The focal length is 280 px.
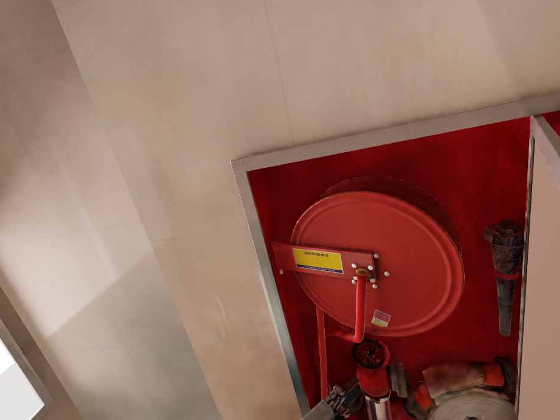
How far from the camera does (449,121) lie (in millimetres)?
571

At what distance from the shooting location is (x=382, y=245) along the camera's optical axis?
68.1cm

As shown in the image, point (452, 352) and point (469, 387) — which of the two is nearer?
point (469, 387)

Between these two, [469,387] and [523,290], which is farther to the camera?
[469,387]

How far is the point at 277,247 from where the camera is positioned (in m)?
0.820

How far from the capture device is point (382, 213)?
650 mm

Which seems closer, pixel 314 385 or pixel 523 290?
pixel 523 290

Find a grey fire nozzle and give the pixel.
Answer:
(505,250)

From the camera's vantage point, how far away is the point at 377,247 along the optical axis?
0.688 meters

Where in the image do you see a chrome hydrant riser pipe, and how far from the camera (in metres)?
[382,419], 1.000 metres

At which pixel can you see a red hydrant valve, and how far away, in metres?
(380, 378), 0.938 metres

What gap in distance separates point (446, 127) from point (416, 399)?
91.0cm

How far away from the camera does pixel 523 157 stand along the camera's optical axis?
0.681 m

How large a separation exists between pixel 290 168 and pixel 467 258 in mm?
621

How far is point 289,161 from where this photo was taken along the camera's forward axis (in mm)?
652

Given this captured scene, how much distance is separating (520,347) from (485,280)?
213 mm

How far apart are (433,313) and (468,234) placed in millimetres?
323

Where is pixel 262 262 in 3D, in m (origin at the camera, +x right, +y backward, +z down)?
(-0.049, -0.764, 0.141)

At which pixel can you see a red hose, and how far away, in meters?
(324, 360), 0.924 meters

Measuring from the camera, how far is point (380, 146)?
32.20 inches

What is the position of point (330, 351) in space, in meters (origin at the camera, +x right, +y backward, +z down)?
(0.197, -1.125, 0.557)
